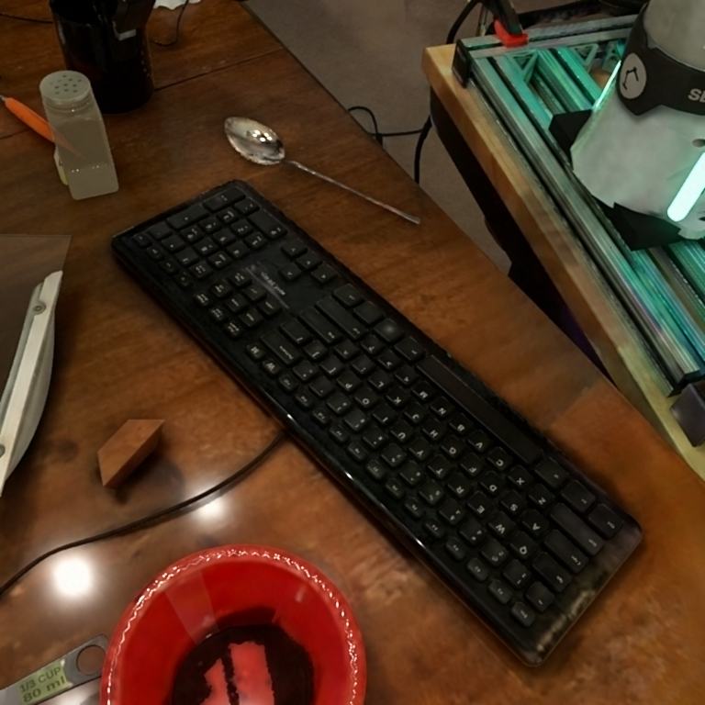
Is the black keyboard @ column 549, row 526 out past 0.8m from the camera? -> no
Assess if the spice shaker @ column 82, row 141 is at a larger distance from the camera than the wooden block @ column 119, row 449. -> yes
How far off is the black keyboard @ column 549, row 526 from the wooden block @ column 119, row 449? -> around 0.300m
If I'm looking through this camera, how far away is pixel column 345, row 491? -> around 0.545m
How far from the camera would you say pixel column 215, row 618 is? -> around 0.476m
